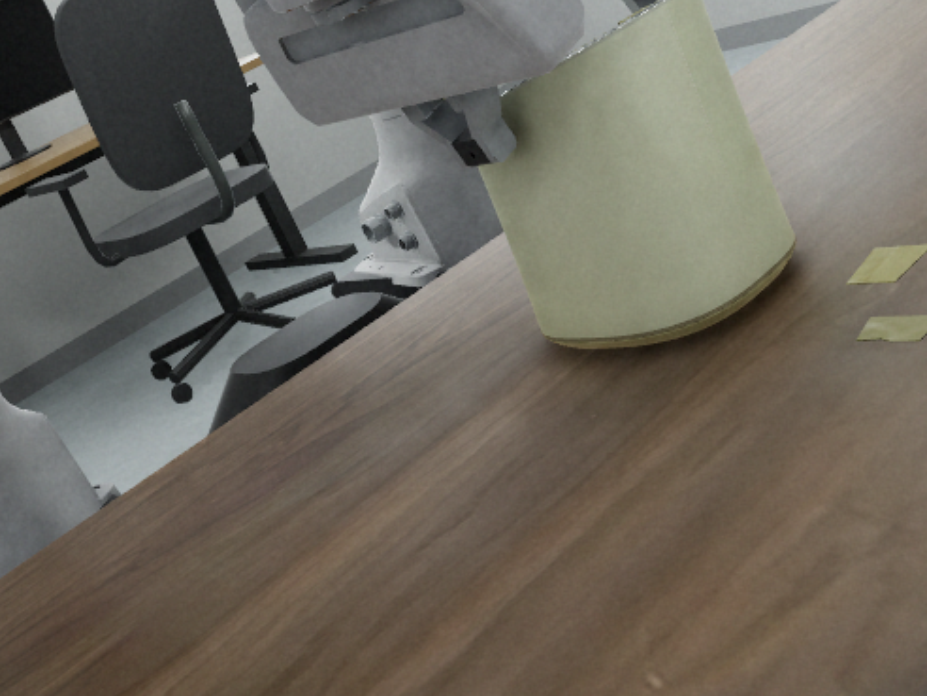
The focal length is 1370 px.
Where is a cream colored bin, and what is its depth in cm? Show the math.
Location: (624, 131)
Opposite edges: (577, 49), (684, 325)
Size in pixels = sqrt((684 - 577)**2 + (325 - 49)**2) = 296 px
Actual size ~ 15.1 cm
Distance from the camera = focal length * actual size / size in pixels = 1370 * 15.1 / 296 = 69.9 cm
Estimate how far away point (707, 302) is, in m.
0.698
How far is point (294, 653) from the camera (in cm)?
56.7
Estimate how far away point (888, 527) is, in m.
0.478
